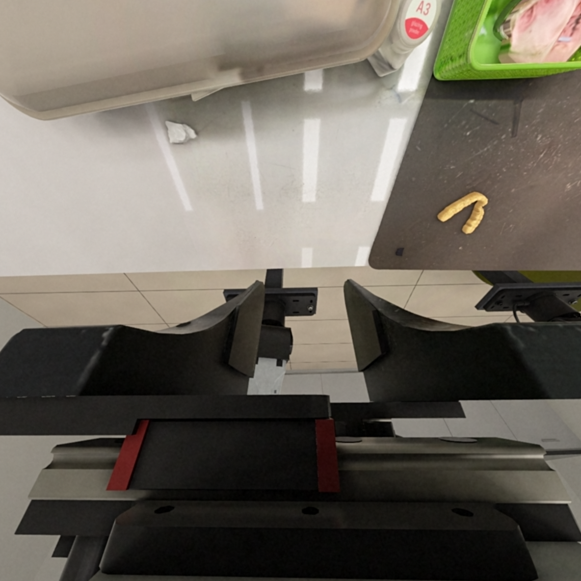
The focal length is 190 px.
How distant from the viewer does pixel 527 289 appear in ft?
1.335

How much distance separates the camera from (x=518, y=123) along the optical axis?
0.216 meters

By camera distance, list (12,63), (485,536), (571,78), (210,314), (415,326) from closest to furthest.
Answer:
(485,536) → (415,326) → (210,314) → (12,63) → (571,78)

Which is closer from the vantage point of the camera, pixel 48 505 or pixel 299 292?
pixel 48 505

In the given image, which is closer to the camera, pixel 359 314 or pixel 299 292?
pixel 359 314

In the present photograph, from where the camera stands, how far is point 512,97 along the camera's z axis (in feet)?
0.660

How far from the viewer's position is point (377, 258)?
35.7 centimetres

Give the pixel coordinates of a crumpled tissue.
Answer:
(175, 136)

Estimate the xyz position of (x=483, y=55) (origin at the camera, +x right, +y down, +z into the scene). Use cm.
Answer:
(19.9, -24.1, 17.9)

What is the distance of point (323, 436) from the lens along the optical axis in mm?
28

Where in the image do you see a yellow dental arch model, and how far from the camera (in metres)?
(479, 210), 0.279 metres

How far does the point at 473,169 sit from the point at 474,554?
1.269ft

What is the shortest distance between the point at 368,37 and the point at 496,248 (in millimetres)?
403

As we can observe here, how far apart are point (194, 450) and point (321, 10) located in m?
0.220

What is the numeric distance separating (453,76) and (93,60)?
0.303m

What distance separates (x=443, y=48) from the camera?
169 mm

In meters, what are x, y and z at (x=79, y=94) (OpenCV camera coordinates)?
(-0.167, -0.157, 0.156)

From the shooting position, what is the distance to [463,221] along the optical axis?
0.994ft

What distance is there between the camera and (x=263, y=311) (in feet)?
1.305
